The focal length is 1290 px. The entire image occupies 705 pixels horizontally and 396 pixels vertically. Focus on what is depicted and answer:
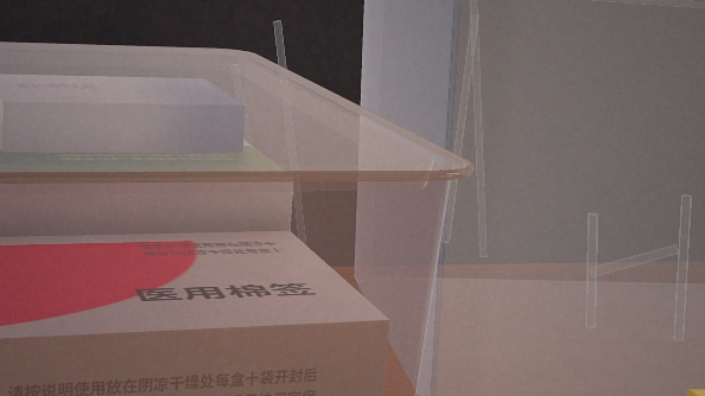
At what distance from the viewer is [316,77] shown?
557 millimetres

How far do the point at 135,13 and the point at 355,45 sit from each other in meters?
0.10

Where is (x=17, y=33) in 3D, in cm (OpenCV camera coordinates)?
(-13.5, -6.6, 51.9)

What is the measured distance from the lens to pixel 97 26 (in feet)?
1.73

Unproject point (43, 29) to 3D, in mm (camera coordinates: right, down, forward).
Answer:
(-126, -69, 522)

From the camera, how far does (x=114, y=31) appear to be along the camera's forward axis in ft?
1.74

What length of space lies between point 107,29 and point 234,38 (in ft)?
0.17

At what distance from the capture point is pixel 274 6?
550mm

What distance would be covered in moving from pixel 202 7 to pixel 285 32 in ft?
0.12

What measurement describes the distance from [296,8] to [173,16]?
5.3cm

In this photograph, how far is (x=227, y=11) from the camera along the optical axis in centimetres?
54.4

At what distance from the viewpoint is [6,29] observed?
0.52m

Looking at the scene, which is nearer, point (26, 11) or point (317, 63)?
point (26, 11)

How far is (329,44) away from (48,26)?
11.9cm

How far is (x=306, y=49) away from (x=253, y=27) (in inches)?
0.99

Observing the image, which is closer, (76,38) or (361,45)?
(76,38)

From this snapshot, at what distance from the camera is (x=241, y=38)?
21.50 inches

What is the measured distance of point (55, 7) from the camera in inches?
20.58

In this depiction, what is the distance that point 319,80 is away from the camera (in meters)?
0.56

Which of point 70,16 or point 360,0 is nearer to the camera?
point 70,16

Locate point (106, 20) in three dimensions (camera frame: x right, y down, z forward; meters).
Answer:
(-0.101, -0.073, 0.529)
